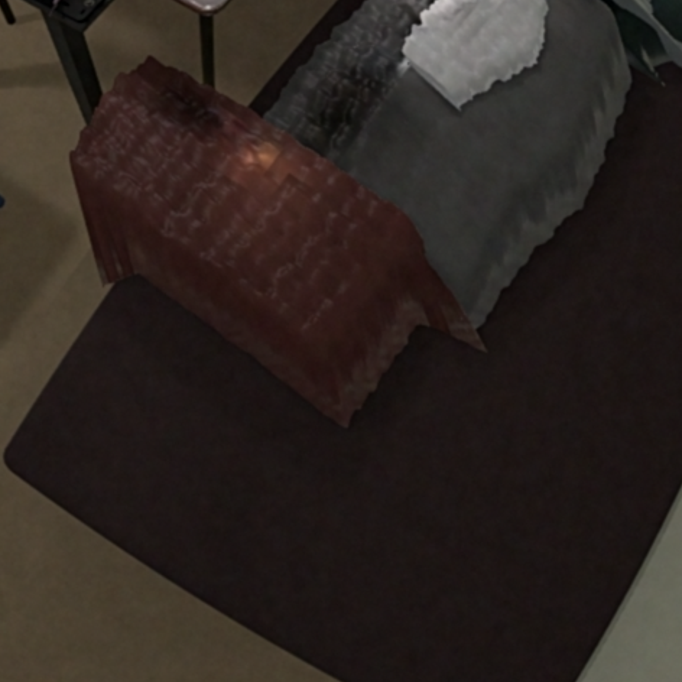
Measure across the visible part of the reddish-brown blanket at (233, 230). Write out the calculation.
Actual size ≈ 65.7 cm
Edges: (78, 140), (409, 333)
Apparent size = √((409 − 78)² + (333 − 140)²) = 383 px
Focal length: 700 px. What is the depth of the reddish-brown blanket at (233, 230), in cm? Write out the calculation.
Distance = focal length × actual size / apparent size = 700 × 65.7 / 383 = 120.1 cm
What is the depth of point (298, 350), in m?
1.10
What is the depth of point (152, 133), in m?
1.08
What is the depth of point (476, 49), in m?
1.13
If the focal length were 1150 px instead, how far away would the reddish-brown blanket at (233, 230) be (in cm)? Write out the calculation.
Distance = focal length × actual size / apparent size = 1150 × 65.7 / 383 = 197.3 cm
